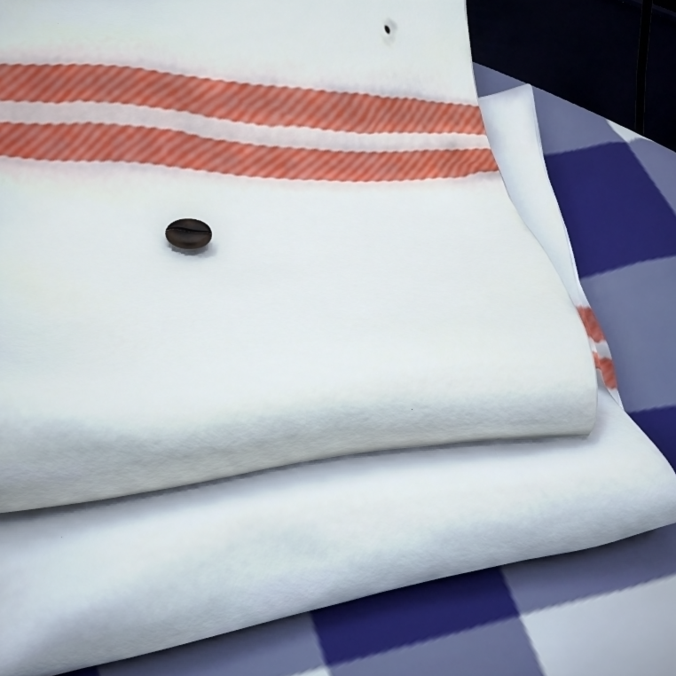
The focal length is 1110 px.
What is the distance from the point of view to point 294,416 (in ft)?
0.678

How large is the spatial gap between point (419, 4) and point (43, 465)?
161 millimetres

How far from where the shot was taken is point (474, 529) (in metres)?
0.222

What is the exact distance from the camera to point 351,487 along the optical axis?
22.0 centimetres

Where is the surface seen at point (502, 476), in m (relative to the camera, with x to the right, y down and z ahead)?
(0.033, 0.028, 0.225)

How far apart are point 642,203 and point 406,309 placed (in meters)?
0.107

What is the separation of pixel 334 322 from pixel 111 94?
3.16 inches

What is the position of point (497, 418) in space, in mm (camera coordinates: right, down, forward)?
(32, 16, 219)

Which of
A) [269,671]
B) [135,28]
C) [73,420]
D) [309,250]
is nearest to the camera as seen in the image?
[73,420]

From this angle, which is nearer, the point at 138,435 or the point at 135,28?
the point at 138,435

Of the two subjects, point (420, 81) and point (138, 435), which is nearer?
point (138, 435)

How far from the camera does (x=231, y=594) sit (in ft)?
0.684

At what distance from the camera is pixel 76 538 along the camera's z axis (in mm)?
209

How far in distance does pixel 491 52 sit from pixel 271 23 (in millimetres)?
759

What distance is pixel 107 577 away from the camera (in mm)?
204

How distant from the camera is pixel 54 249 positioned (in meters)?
0.234

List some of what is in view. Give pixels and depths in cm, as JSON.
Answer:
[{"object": "coffee bean", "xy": [181, 228], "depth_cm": 23.7}]

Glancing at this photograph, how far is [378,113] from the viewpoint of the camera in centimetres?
27.3
